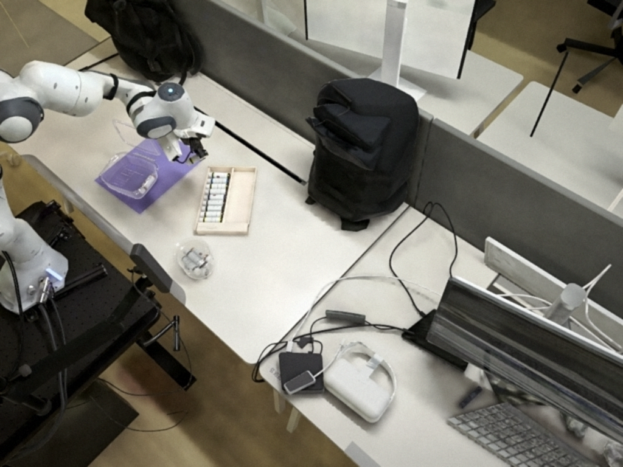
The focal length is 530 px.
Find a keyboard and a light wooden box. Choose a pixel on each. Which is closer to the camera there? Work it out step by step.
Keyboard: at (539, 444), depth ≈ 138.0 cm
Light wooden box: at (241, 176), depth ≈ 193.3 cm
Compare the depths: 138.0 < 193.3
Answer: keyboard
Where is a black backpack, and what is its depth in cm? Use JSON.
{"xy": [374, 131], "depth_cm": 146.6}
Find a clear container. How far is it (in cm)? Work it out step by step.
Position in the image: (134, 168)
Edges: (107, 163), (154, 182)
Size in pixels = √((154 - 107)² + (182 - 163)²) = 51 px
Real size ≈ 18.6 cm
Distance from the camera = focal length × real size / size in pixels = 530 × 18.6 / 51 = 193.3 cm
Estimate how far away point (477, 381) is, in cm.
148.7
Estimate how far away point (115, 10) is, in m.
2.024
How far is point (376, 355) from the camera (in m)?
1.484
